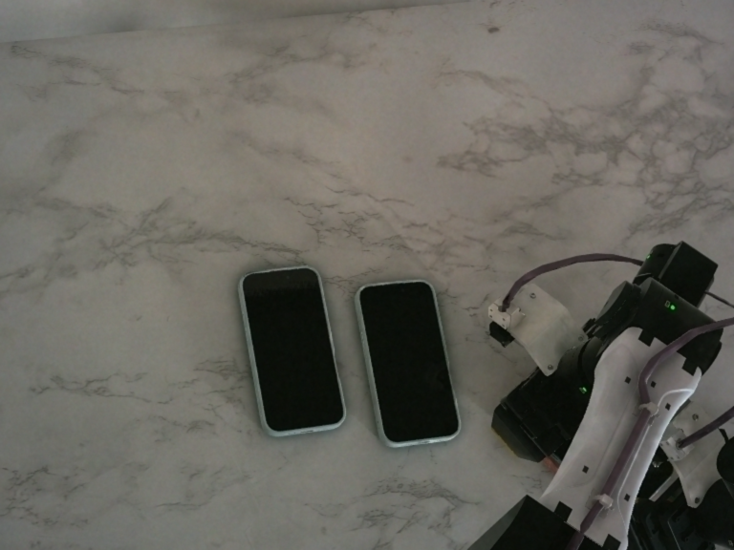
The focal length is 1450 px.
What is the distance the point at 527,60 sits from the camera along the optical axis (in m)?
1.46

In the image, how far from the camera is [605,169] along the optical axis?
1.43m

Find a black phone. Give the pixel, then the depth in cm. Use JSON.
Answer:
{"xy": [277, 306], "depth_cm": 129.2}

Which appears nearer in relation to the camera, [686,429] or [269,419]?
[686,429]

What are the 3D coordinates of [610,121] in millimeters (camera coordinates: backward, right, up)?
(-1454, 243, 153)

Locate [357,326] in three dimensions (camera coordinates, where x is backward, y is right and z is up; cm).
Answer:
(-131.6, -0.8, -4.6)

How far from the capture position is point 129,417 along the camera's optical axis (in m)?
1.24

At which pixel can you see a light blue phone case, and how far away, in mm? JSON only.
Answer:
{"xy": [363, 335], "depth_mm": 1302}

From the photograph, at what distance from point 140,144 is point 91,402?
0.25 meters

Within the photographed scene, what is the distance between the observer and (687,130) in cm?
147.2

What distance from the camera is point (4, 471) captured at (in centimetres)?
119.9

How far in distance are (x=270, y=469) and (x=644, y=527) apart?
12.53 inches

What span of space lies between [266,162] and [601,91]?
14.10 inches

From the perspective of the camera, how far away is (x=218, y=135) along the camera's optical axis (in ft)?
4.43

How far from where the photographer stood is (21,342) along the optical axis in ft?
4.07

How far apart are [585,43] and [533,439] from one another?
45.4 centimetres

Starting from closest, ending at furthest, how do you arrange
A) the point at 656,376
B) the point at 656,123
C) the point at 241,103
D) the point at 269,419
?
1. the point at 656,376
2. the point at 269,419
3. the point at 241,103
4. the point at 656,123

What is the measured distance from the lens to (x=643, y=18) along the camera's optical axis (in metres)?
1.51

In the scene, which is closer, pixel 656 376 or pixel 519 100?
pixel 656 376
